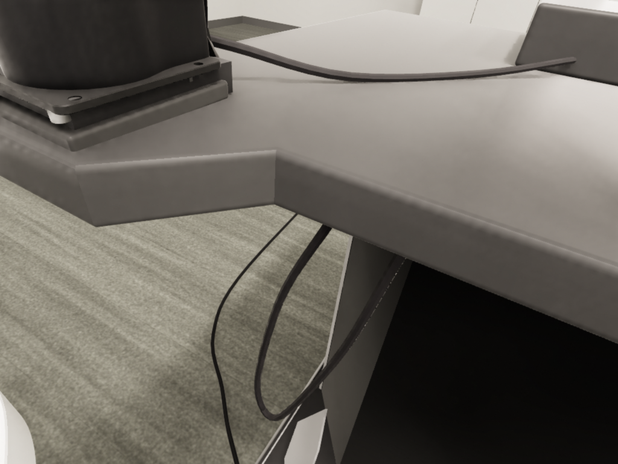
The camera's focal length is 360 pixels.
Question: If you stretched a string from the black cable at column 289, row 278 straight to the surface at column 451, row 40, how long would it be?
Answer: 39.5 cm

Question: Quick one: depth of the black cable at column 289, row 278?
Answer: 23.1 cm

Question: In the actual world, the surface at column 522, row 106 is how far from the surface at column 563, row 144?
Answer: 6.6 cm

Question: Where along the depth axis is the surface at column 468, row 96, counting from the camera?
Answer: 26.9 cm

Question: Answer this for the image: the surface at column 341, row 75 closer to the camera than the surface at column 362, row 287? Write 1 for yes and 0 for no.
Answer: 1

